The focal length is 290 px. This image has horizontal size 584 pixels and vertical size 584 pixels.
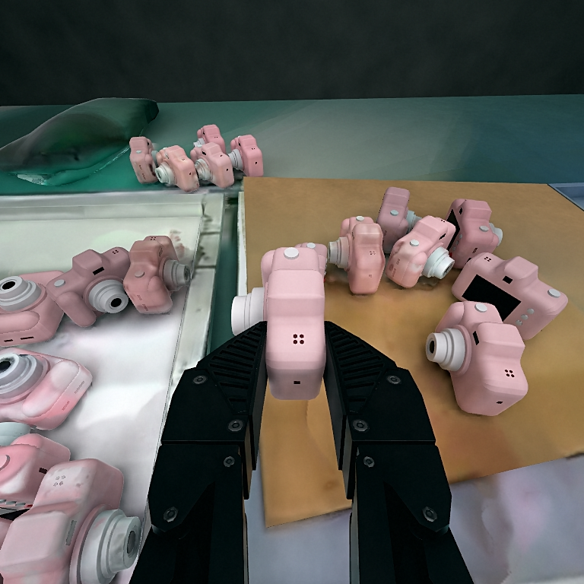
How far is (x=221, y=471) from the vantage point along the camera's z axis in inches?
2.85

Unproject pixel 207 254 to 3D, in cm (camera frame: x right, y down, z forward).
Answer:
(-10.3, -4.6, 34.9)

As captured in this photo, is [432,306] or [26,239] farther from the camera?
[26,239]

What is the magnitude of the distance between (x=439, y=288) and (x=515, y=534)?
21.1 cm

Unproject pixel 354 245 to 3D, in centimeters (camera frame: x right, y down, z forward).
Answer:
(6.3, -4.6, 28.9)

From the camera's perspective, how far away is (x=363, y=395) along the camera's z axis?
0.101 m

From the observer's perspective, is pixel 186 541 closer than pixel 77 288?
Yes

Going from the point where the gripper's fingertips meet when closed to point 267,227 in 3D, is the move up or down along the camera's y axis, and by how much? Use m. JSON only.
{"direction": "up", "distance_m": 0.116}

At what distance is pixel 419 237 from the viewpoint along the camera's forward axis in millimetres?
294

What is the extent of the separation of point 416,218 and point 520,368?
202mm

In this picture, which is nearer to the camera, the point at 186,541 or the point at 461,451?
the point at 186,541

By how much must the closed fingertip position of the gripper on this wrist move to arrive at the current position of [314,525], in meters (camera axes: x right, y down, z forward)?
(0.013, 0.122, 0.028)

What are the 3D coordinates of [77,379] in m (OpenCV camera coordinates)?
(-0.179, 0.073, 0.239)

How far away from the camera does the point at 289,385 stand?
5.55 inches

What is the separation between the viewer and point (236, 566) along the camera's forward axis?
54 millimetres

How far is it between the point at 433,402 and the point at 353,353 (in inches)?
6.19

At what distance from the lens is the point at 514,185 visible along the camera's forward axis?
474 mm

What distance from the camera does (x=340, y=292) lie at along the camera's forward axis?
0.315m

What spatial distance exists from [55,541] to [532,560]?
0.266 m

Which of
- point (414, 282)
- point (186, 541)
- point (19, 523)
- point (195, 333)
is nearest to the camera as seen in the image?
point (186, 541)

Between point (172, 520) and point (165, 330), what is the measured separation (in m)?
0.258

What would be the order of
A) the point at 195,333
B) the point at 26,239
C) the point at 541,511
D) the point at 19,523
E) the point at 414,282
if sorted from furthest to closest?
the point at 26,239, the point at 414,282, the point at 195,333, the point at 541,511, the point at 19,523

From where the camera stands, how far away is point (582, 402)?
0.236 m

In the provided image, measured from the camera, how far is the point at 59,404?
0.227m

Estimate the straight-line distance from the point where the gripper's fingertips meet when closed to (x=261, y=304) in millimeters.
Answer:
28

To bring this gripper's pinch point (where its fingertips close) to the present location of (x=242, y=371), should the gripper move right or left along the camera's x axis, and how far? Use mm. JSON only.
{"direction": "left", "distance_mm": 21}
